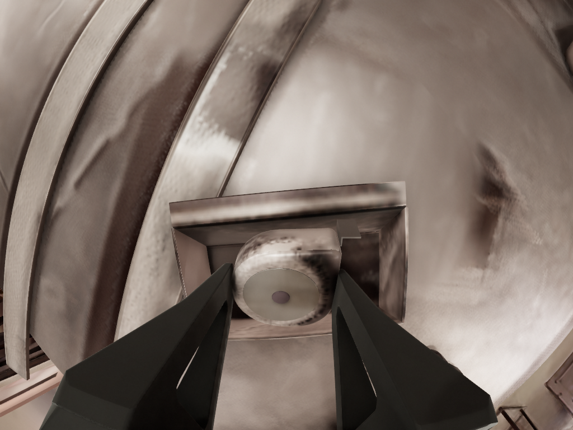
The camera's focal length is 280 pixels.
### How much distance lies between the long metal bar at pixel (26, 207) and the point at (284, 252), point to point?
19.7 cm

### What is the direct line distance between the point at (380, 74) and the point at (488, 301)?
16.7 cm

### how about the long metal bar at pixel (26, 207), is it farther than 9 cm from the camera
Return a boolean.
true

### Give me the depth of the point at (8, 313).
15.5 cm

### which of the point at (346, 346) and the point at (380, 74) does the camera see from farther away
the point at (380, 74)

